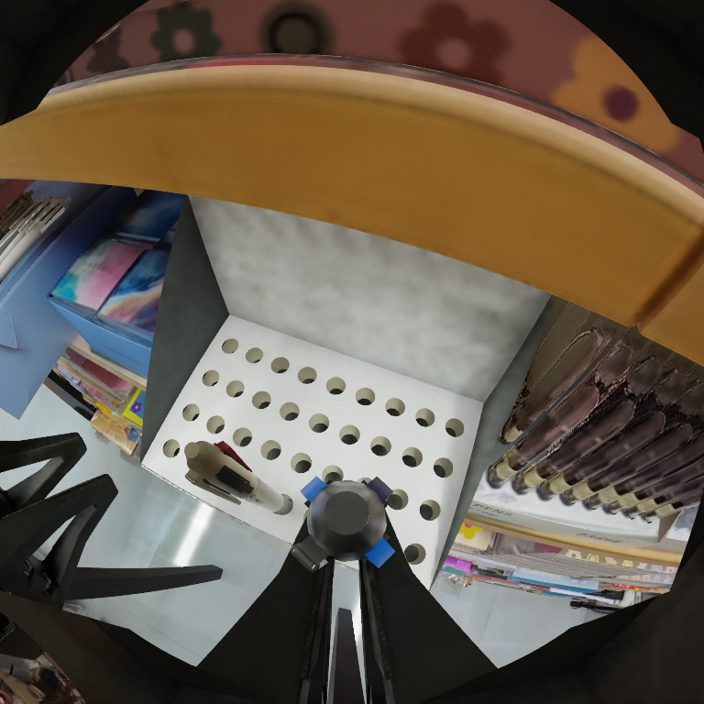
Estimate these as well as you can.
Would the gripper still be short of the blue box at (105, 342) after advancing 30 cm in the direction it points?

No

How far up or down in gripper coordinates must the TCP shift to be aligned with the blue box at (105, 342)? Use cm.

Down: 1.8 cm

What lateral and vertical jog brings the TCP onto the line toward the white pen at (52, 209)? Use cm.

Left: 25.0 cm, up: 8.5 cm

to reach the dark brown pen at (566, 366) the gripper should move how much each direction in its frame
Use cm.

Right: 9.2 cm, up: 1.6 cm, forward: 4.9 cm

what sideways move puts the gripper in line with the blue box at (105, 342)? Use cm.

Left: 17.9 cm

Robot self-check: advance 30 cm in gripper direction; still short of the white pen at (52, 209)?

No

